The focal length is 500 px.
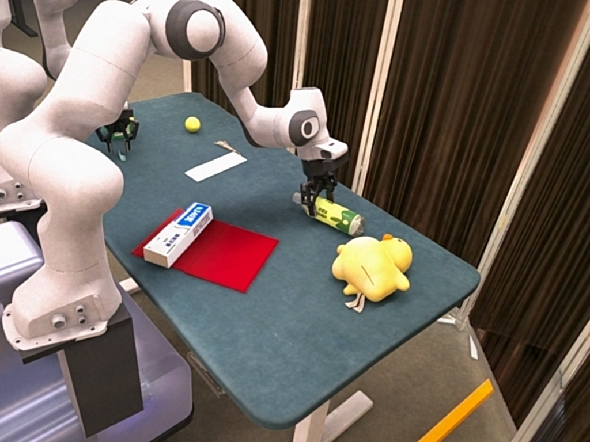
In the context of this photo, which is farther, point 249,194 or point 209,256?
point 249,194

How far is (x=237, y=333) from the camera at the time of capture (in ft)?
3.41

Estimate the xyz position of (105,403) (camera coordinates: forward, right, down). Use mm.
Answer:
(1144, -436, 420)

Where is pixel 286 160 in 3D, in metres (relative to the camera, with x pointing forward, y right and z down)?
(1.668, -0.030, -0.204)

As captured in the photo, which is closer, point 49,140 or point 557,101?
point 49,140

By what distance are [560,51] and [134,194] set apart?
51.75 inches

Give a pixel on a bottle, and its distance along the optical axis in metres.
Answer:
[354,224], 1.318 metres

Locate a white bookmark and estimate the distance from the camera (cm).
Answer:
[200,171], 154.9 cm

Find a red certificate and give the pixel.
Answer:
(214,255)

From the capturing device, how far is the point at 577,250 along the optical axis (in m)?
1.39

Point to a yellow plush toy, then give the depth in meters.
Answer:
(371, 264), 1.122 meters

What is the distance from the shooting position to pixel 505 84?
1.60 metres

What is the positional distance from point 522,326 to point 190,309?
3.742ft

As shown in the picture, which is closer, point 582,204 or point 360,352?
point 360,352

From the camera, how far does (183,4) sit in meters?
0.83

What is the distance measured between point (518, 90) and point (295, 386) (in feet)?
3.94

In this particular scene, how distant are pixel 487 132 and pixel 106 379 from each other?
1.39 metres

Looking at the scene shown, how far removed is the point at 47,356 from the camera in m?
1.23

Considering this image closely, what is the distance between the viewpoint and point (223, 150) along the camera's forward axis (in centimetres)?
167.9

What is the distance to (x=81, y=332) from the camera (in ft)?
3.21

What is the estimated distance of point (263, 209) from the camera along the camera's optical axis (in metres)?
1.42
